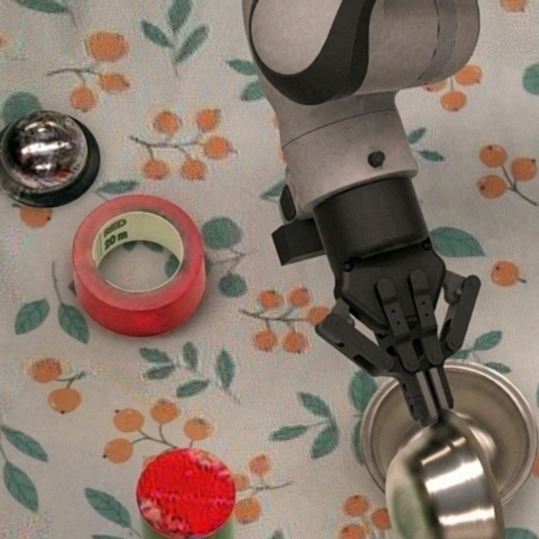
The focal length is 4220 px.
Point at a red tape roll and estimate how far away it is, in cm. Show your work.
Position in the image: (159, 303)
Edges: (132, 194), (145, 336)
Size in the image = sqrt((145 - 132)^2 + (336 - 194)^2) = 143 px
Real size ≈ 10.9 cm
Depth = focal length * real size / size in the image = 4220 * 10.9 / 143 = 321.7 cm
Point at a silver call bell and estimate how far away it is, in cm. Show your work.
Position in the image: (41, 163)
Edges: (50, 109), (50, 207)
Size in the image = 207 - 109 = 98 px
Real size ≈ 7.6 cm
Depth = focal length * real size / size in the image = 4220 * 7.6 / 98 = 327.3 cm
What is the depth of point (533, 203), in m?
3.293
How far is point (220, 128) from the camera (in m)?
3.304
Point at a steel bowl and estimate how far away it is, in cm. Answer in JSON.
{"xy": [436, 510], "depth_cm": 295.3}
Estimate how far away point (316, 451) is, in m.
3.182
